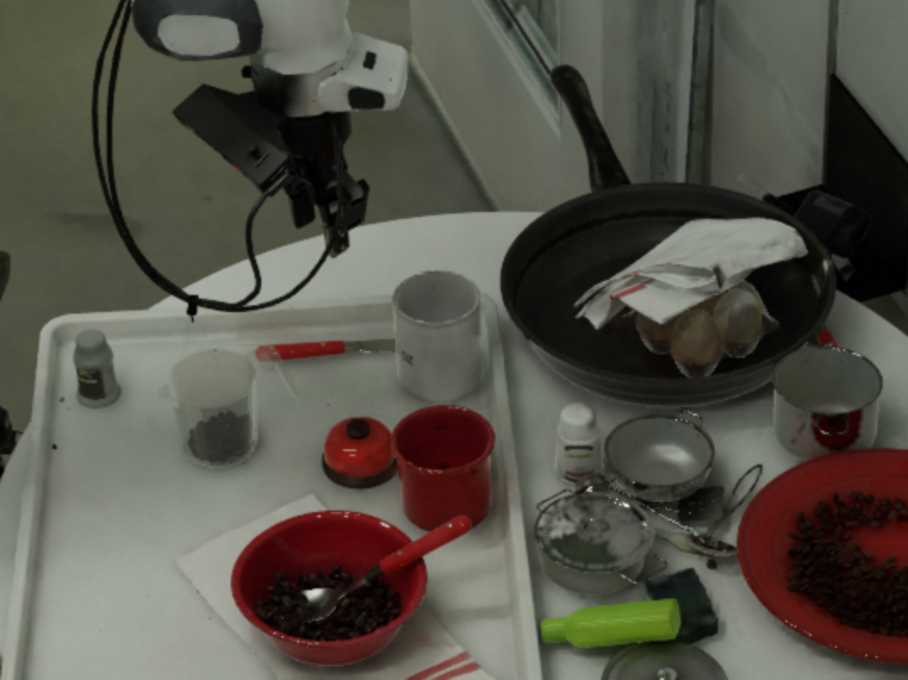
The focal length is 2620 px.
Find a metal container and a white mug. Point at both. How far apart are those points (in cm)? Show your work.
Metal container: pixel (678, 470), depth ≈ 233.6 cm
White mug: pixel (428, 351), depth ≈ 242.0 cm
Gap in the image plane ≈ 23.5 cm
Depth gap = 242.0 − 233.6 = 8.4 cm
Straight-line distance = √(gap in the image plane² + depth gap²) = √(23.5² + 8.4²) = 25.0 cm
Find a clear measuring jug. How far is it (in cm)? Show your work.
Position in the image: (206, 407)
Edge pixels: (208, 349), (254, 446)
Size in the image = √((254 − 208)² + (446 − 349)²) = 107 px
Physical size ≈ 9.9 cm
Distance = focal length × physical size ÷ size in the image = 2620 × 9.9 ÷ 107 = 242.4 cm
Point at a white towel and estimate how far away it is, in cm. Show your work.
Position in the image: (679, 270)
Edge pixels: (586, 316), (780, 222)
Size in the image = √((780 − 586)² + (316 − 222)²) = 216 px
Physical size ≈ 20.5 cm
Distance = focal length × physical size ÷ size in the image = 2620 × 20.5 ÷ 216 = 248.7 cm
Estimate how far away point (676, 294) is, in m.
2.418
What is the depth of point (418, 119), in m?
4.145
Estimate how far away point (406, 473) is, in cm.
228.8
